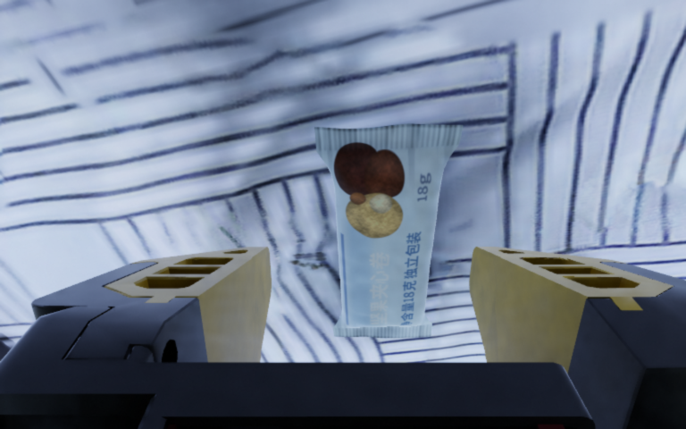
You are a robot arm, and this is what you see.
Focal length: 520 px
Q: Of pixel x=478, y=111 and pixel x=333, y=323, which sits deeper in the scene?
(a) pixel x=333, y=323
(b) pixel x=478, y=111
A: (a)
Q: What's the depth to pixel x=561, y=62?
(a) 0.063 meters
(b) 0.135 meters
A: (b)
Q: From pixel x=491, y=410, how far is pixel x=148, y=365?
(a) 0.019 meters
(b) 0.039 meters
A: (b)
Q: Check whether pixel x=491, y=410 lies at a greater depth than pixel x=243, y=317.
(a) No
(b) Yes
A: (a)
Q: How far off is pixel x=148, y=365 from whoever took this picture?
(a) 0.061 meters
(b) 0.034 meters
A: (a)
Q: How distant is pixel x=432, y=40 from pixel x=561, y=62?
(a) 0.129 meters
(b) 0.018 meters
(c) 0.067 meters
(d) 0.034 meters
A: (d)
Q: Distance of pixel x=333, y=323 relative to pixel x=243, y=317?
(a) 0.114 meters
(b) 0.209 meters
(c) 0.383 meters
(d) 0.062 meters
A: (a)
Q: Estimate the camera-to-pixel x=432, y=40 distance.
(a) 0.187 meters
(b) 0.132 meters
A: (b)
